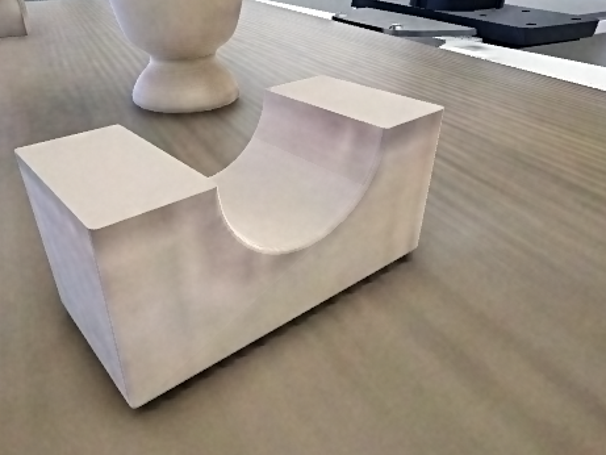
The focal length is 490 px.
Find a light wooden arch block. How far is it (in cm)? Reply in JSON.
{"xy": [297, 236], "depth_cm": 7.6}
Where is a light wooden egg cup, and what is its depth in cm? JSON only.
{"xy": [183, 13], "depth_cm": 15.6}
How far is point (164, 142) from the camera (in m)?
0.153
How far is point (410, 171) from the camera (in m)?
0.084
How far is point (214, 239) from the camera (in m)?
0.062
